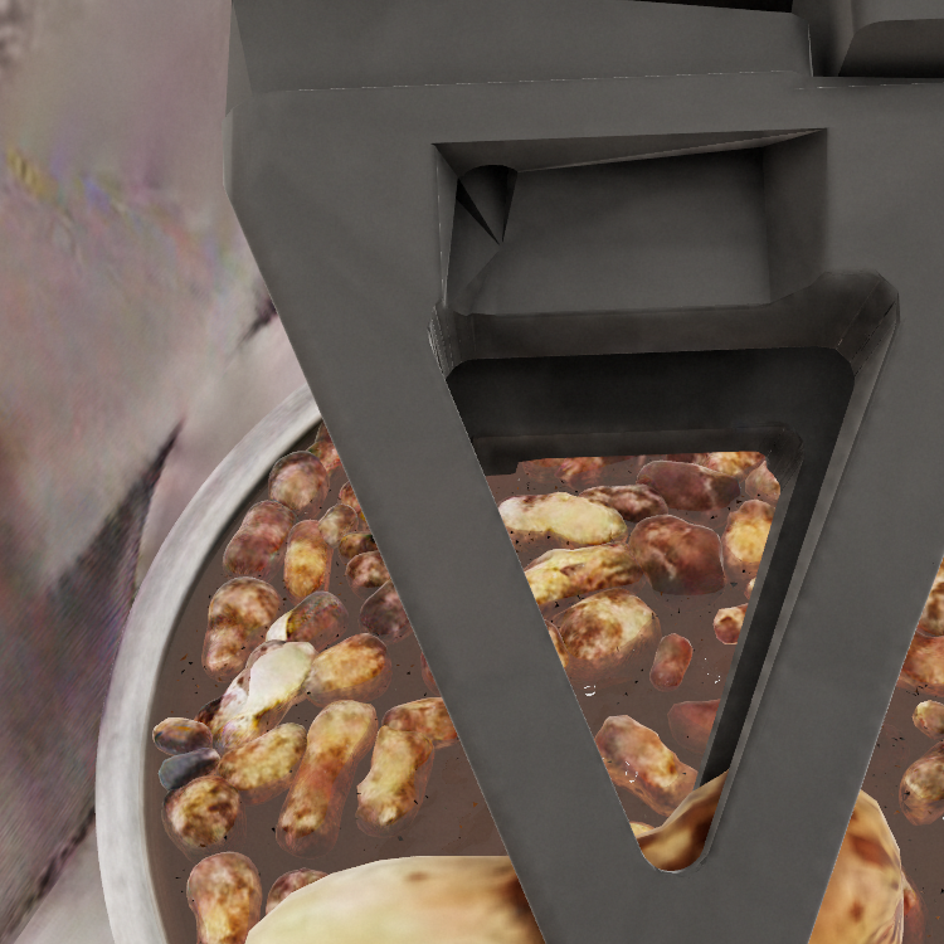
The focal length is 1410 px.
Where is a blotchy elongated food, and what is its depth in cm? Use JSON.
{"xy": [637, 745], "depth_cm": 59.0}
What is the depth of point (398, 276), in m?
0.108
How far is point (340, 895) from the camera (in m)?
0.124
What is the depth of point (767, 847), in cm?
11.2
